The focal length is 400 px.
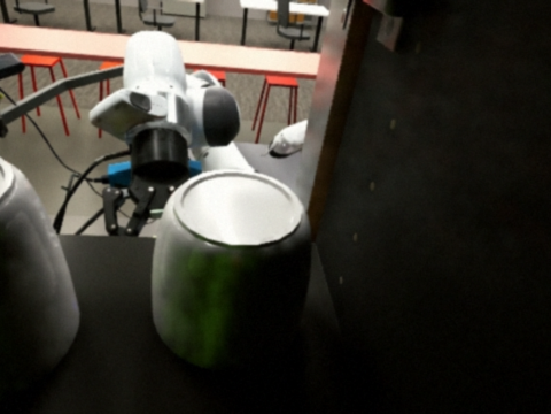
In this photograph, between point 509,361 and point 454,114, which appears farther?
point 454,114

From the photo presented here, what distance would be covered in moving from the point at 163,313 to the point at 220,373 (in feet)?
0.134

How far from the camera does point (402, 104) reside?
0.559ft

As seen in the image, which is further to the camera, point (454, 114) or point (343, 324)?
point (343, 324)

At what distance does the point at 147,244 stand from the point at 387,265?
0.157m

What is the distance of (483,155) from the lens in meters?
0.120

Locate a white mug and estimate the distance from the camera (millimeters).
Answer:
[210,235], 167 millimeters

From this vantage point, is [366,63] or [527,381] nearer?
[527,381]

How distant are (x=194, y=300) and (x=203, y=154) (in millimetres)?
885

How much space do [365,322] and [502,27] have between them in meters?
0.135

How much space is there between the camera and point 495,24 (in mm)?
118

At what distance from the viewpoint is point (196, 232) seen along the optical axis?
6.59 inches

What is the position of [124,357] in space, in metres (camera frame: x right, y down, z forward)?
(-0.074, 0.074, 0.196)

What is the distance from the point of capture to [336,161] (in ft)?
0.823

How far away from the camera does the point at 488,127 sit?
0.389ft

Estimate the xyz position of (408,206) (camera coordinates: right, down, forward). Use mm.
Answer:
(52, 0, 162)

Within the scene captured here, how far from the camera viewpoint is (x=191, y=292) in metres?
0.173

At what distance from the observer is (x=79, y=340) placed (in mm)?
199
